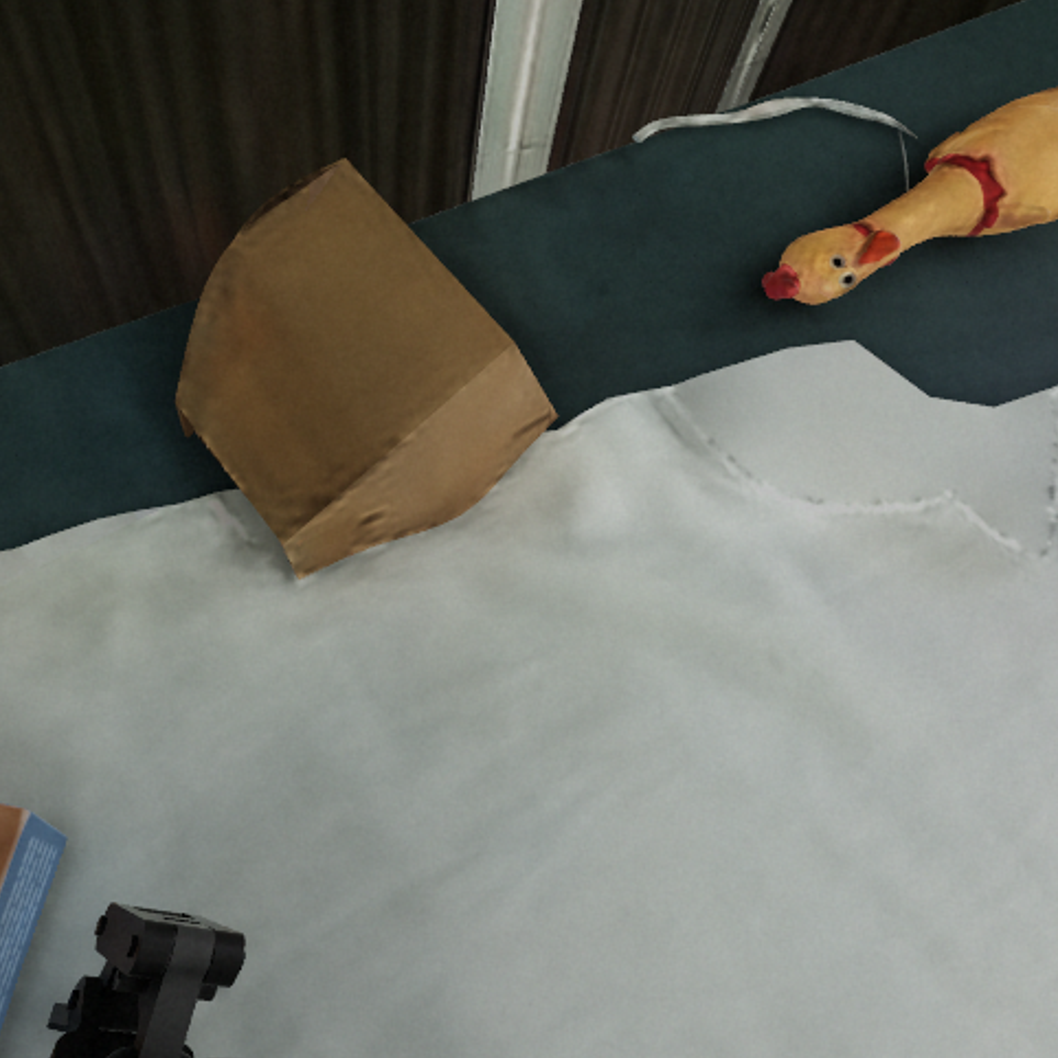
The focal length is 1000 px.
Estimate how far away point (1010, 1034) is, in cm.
37.8
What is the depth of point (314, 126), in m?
0.775
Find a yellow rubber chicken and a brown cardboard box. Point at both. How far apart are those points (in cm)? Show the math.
Yellow rubber chicken: at (986, 194), depth ≈ 55.7 cm
Brown cardboard box: at (378, 336), depth ≈ 41.8 cm
Offset in the image plane ≈ 32.5 cm
Depth offset = 55.7 - 41.8 = 13.9 cm
Straight-line distance = √(offset in the image plane² + depth offset²) = √(32.5² + 13.9²) = 35.3 cm
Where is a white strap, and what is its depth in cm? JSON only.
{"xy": [786, 104], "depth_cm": 62.0}
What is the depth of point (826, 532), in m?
0.474
